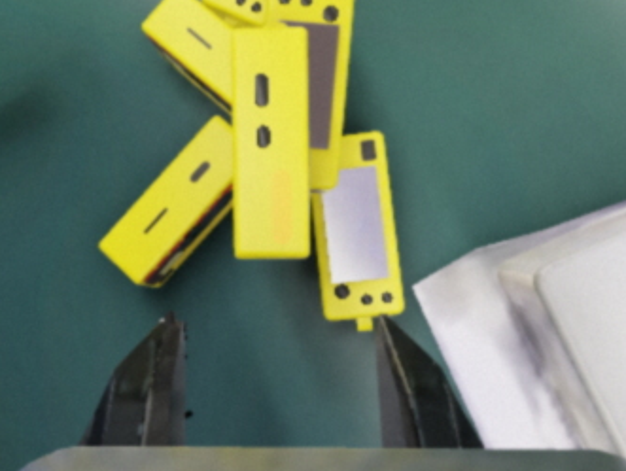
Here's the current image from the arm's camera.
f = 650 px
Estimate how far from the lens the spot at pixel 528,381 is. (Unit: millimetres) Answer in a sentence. It's 224 millimeters away.
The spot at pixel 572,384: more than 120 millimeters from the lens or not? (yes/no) Yes.
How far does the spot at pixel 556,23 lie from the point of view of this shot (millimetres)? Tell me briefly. 242 millimeters or so.
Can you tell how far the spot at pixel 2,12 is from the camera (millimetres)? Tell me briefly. Roughly 257 millimeters from the viewpoint.
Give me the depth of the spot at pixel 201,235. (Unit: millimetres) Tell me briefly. Around 233 millimeters.
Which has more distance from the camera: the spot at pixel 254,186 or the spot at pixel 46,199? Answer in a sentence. The spot at pixel 46,199 is further.
